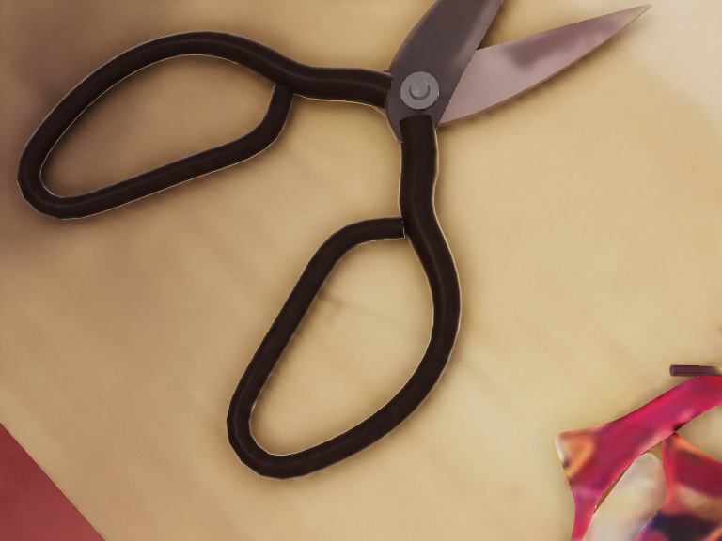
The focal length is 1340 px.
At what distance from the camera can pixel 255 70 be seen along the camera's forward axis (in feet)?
1.060

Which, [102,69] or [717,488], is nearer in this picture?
[717,488]

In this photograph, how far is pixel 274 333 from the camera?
0.987 feet

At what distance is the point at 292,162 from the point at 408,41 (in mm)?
40

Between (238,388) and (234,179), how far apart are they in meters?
0.053

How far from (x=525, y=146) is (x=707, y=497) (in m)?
0.091

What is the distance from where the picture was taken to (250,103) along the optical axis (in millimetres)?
326

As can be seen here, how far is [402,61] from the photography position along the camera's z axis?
317mm

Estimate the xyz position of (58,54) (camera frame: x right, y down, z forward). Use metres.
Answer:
(-0.076, -0.054, 0.335)

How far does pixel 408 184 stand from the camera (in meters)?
0.307

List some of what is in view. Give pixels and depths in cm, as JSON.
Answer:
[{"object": "black scissors", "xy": [470, 86], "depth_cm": 31.7}]

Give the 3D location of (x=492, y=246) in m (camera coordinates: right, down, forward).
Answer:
(0.030, -0.006, 0.309)

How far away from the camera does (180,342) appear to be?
309 millimetres

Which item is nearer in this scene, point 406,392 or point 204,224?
point 406,392

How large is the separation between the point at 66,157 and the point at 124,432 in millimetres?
71

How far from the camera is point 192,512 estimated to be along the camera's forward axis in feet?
0.972

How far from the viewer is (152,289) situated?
0.313 meters

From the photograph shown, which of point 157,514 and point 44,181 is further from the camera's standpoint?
point 44,181
